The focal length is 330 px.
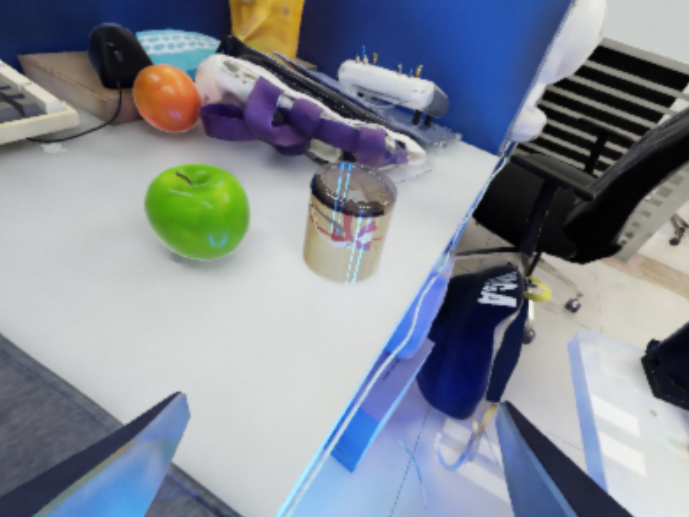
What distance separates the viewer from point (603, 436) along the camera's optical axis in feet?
0.764

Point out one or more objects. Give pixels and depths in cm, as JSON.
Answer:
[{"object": "office chair", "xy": [517, 205], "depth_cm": 108.6}, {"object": "orange red fruit", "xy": [177, 108], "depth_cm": 44.2}, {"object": "dark backpack", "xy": [469, 314], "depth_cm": 78.9}, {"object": "green apple", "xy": [198, 230], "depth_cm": 27.9}]

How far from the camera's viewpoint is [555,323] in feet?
4.381

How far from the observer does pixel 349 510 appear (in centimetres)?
79.7

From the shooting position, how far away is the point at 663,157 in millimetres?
767

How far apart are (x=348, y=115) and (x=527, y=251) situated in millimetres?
774

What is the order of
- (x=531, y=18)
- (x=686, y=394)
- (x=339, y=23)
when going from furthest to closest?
(x=339, y=23) > (x=531, y=18) > (x=686, y=394)

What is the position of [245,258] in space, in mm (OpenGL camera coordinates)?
(-84, 0, -329)

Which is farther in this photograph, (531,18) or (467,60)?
(467,60)

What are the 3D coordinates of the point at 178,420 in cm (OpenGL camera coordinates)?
(-4.2, -4.3, -9.5)

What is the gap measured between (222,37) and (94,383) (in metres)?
0.489

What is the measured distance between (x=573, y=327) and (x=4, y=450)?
1.667 metres

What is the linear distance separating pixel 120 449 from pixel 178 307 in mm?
215

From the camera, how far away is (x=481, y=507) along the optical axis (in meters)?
0.822

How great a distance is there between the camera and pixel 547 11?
488 millimetres

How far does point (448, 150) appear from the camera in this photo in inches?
23.97

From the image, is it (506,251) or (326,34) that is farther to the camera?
(506,251)

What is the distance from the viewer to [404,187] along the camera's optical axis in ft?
1.568
